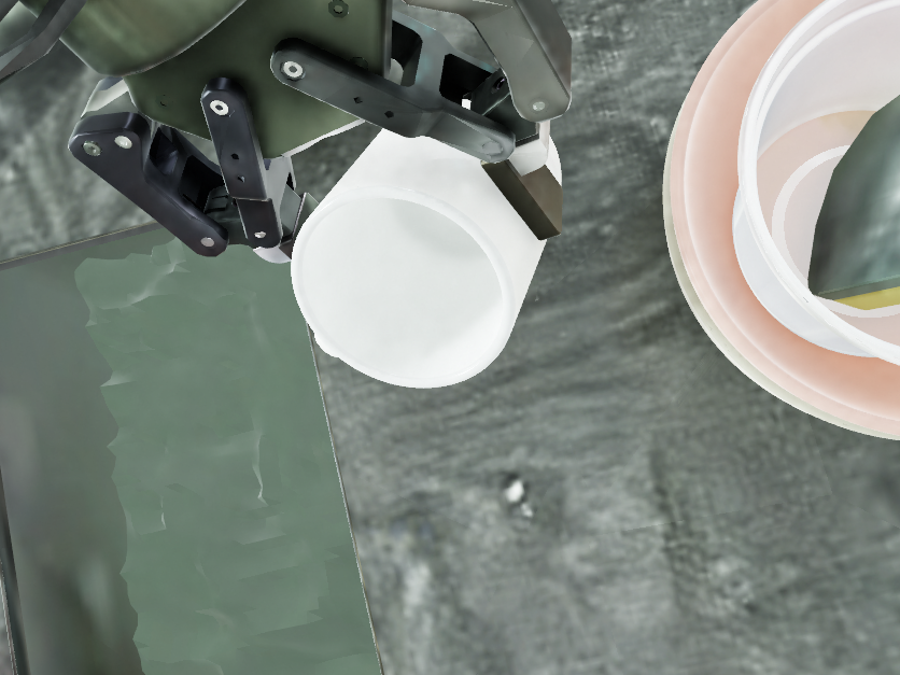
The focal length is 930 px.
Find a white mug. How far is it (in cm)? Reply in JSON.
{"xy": [370, 256], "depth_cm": 32.7}
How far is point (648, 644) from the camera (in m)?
0.344
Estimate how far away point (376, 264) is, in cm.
32.8
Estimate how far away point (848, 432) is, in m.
0.346
